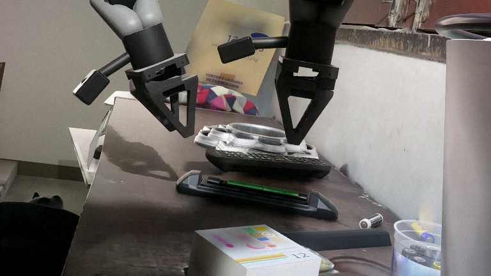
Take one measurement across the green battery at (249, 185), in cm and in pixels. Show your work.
Actual span ≈ 4.9 cm
Endpoints: (227, 181), (263, 188)
Span in the image = √((263 - 227)² + (188 - 181)²) = 37 px
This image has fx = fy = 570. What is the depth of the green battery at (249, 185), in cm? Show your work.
Depth = focal length · actual span / span in the image = 570 · 4.9 / 37 = 75.5 cm
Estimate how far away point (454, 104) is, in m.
0.208
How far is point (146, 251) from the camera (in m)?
0.558
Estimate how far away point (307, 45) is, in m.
0.664
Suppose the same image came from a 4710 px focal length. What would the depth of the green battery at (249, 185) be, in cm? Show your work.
Depth = focal length · actual span / span in the image = 4710 · 4.9 / 37 = 623.8 cm
